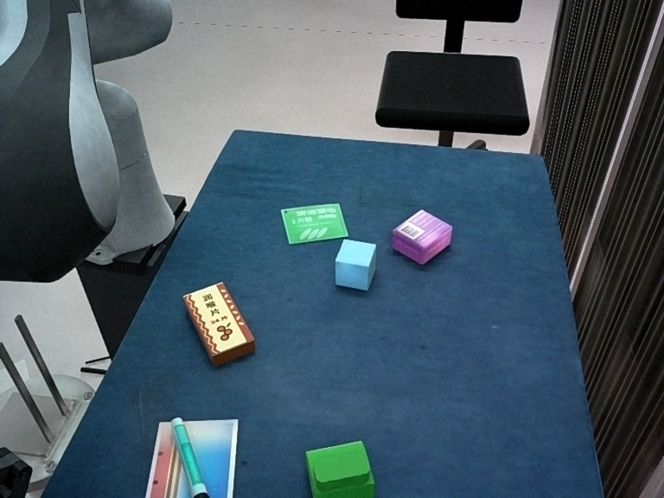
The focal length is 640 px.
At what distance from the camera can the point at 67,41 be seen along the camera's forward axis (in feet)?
0.990

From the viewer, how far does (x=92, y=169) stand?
0.282 meters

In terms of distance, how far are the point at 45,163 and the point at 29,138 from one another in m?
0.011

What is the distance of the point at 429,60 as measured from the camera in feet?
6.781

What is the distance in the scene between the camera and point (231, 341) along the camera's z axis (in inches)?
32.36

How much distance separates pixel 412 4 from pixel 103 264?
1.480 meters

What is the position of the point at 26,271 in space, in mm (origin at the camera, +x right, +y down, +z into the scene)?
(-133, 10, 277)

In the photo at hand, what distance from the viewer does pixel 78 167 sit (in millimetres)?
274

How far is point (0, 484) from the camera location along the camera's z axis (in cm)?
38.3

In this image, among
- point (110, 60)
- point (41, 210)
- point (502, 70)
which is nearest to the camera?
point (41, 210)

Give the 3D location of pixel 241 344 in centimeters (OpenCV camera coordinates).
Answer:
(-11.7, 12.3, 82.1)

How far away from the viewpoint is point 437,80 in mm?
1957

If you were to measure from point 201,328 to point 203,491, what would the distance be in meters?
0.226

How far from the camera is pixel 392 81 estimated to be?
1.956m

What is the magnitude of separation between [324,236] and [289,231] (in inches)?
2.32

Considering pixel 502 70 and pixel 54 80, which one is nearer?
pixel 54 80

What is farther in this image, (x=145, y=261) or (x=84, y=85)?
(x=145, y=261)
